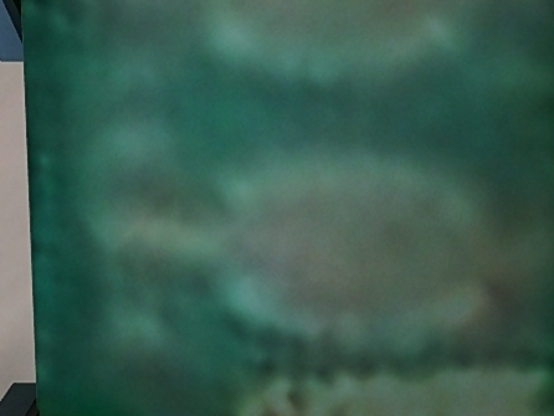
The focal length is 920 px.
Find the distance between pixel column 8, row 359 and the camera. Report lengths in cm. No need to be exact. About 36 cm.
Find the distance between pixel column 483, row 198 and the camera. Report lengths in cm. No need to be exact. About 12 cm.
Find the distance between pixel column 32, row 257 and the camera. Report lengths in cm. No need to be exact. About 13 cm.
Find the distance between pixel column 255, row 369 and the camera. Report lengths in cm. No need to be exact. About 13 cm.
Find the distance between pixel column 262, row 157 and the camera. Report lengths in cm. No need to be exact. About 13 cm.
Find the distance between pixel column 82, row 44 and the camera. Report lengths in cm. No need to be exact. About 13 cm.
